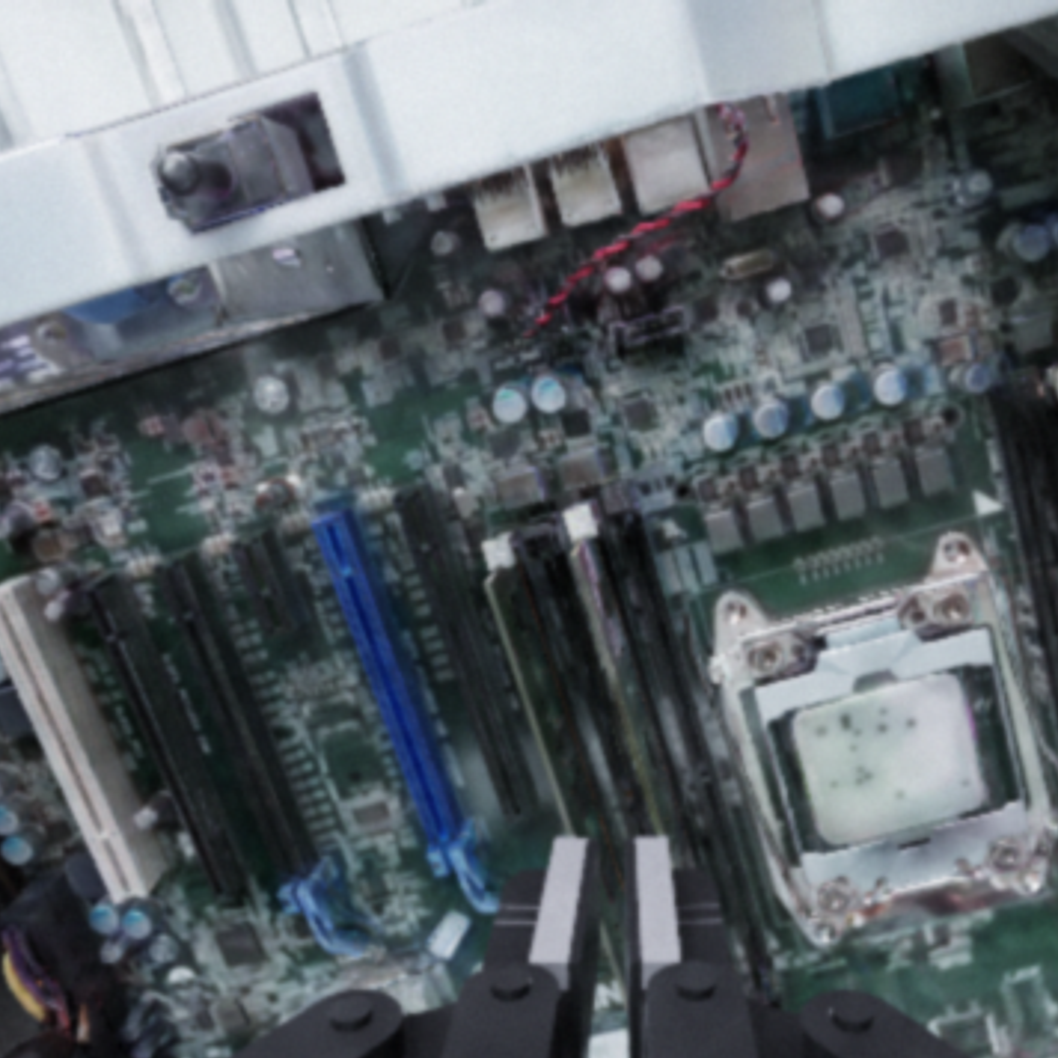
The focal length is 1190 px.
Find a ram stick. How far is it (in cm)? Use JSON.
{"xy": [643, 744], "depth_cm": 28.2}
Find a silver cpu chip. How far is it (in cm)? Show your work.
Position in the image: (934, 771)
Opposite edges: (802, 780), (977, 736)
Size in pixels = sqrt((977 - 802)^2 + (780 - 736)^2) = 180 px
True size: about 4.6 cm
Distance = focal length * true size / size in pixels = 1190 * 4.6 / 180 = 30.4 cm
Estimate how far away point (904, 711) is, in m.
0.297
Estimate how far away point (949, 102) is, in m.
0.261
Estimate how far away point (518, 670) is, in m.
0.267
